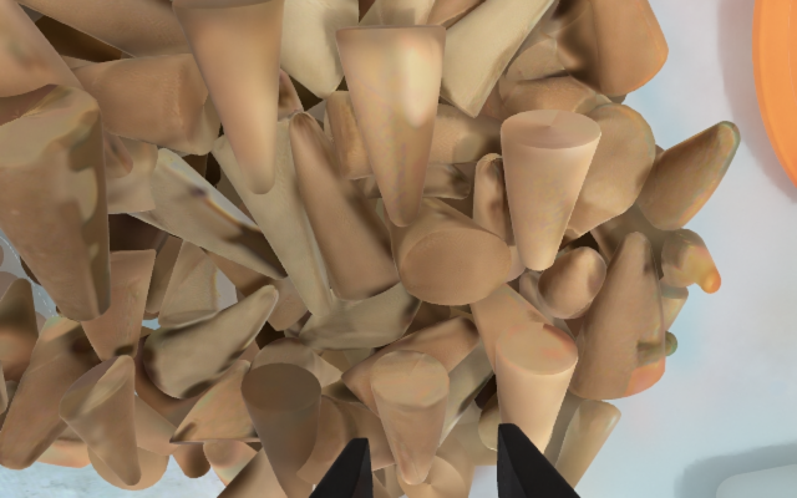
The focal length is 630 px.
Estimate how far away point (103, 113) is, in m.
0.114
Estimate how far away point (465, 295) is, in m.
0.139
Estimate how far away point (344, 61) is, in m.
0.106
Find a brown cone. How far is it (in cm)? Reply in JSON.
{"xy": [292, 417], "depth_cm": 13.2}
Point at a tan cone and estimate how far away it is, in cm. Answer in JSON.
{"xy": [549, 159], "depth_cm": 10.7}
